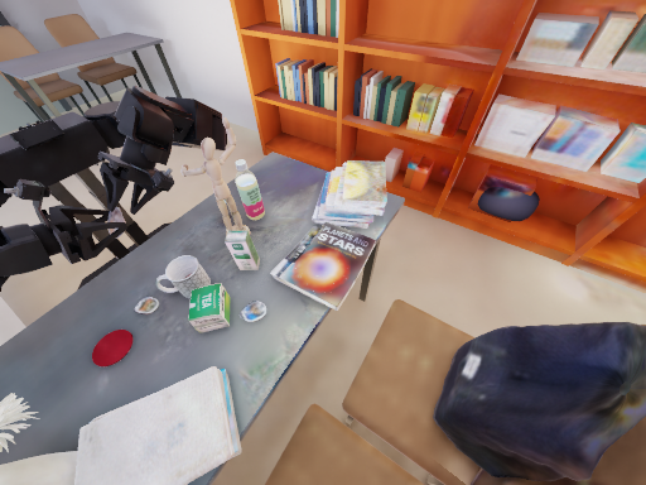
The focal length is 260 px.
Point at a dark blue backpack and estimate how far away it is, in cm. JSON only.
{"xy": [495, 380], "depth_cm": 61.7}
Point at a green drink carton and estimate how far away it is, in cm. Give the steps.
Location: (242, 250)
Edges: (232, 255), (254, 245)
Size in the image = √((254 - 232)² + (255 - 245)²) = 24 px
Actual size ≈ 6.4 cm
Depth = focal length · actual size / size in the image = 260 · 6.4 / 24 = 69.3 cm
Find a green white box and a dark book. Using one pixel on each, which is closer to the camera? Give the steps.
Green white box: pixel (207, 298), depth ≈ 60.8 cm
Dark book: pixel (326, 260), depth ≈ 69.8 cm
Compare the depths: 60.8 < 69.8
Closer: green white box
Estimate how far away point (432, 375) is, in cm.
83.1
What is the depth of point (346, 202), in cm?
77.1
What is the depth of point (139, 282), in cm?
72.9
